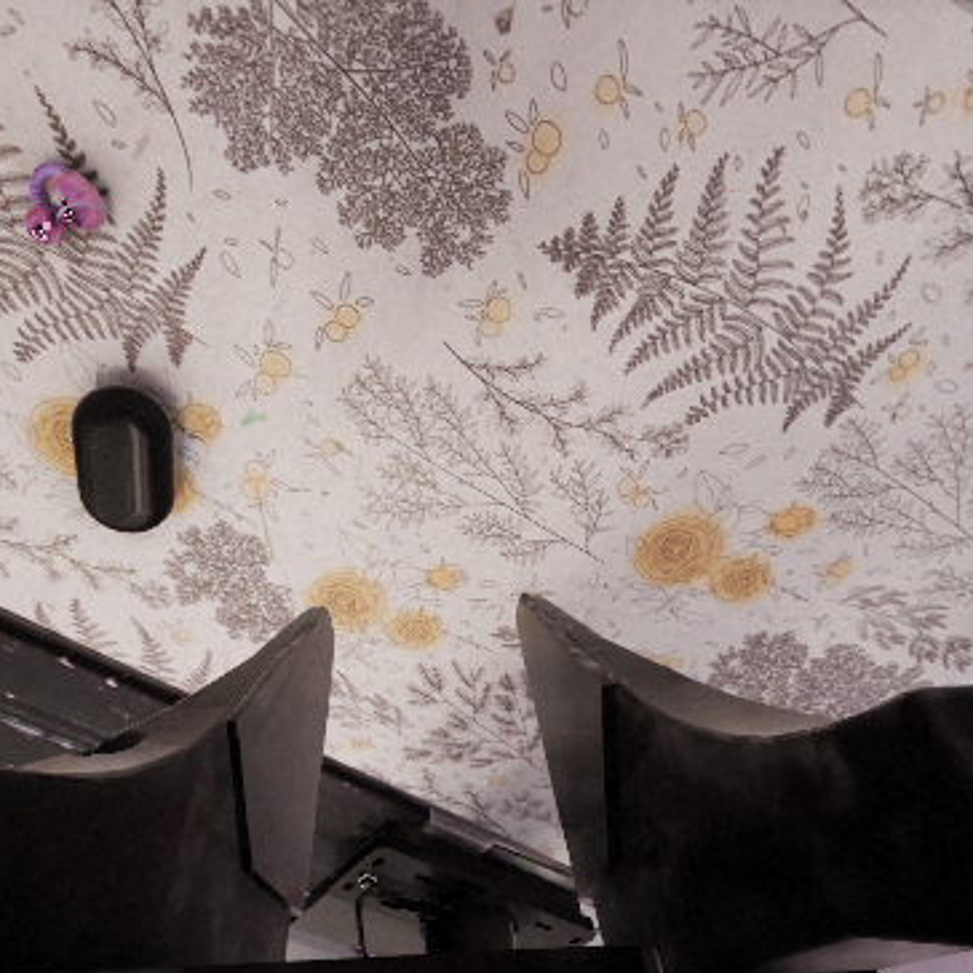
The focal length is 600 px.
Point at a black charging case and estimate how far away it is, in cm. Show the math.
Location: (113, 466)
Opposite edges: (118, 385), (128, 534)
Size in pixels = √((128 - 118)² + (534 - 385)²) = 149 px
True size ≈ 6.6 cm
Distance = focal length · true size / size in pixels = 600 · 6.6 / 149 = 26.6 cm
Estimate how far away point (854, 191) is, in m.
0.22
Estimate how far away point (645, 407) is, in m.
0.27
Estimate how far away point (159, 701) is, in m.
0.35
